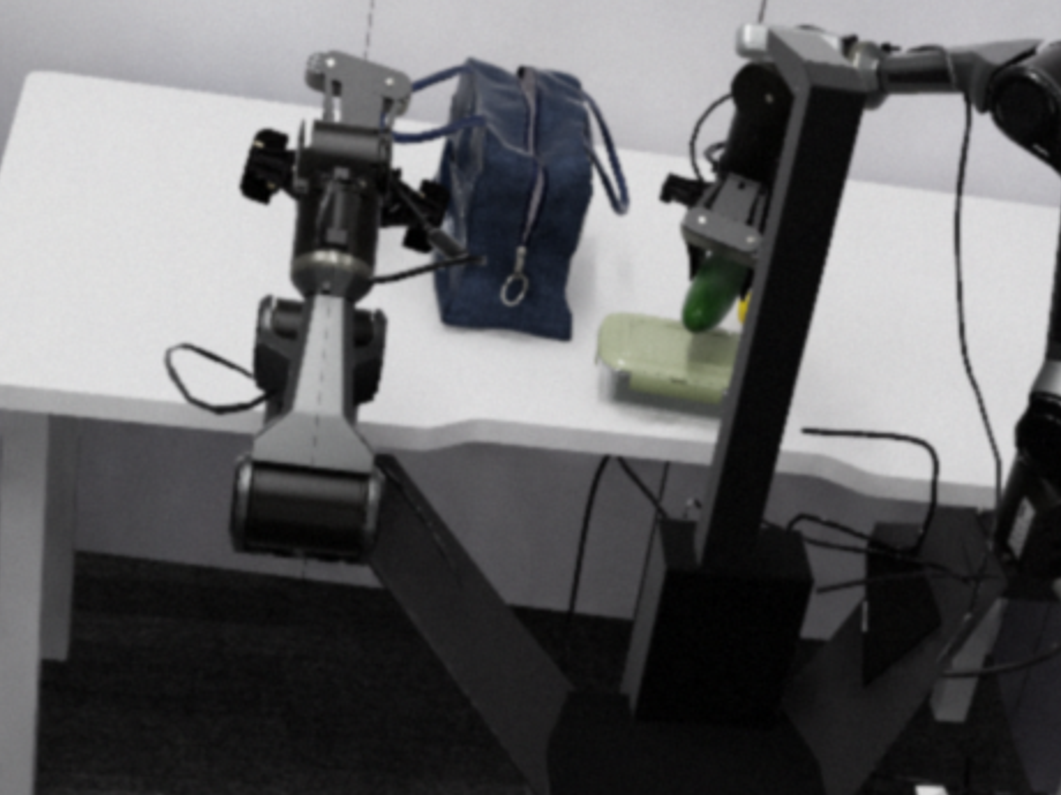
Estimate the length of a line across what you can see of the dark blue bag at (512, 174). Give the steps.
Real span ≈ 28.0 cm
Opposite edges: (482, 59), (556, 340)
Span in pixels = sqrt((556 - 482)^2 + (340 - 59)^2) = 291 px
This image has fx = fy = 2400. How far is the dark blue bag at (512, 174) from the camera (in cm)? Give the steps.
Distance = focal length * real span / span in pixels = 2400 * 28.0 / 291 = 230.9 cm
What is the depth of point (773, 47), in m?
1.752
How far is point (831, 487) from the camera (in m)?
2.944
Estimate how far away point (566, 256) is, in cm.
221.3
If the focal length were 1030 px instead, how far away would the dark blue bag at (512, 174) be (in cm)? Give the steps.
Distance = focal length * real span / span in pixels = 1030 * 28.0 / 291 = 99.1 cm
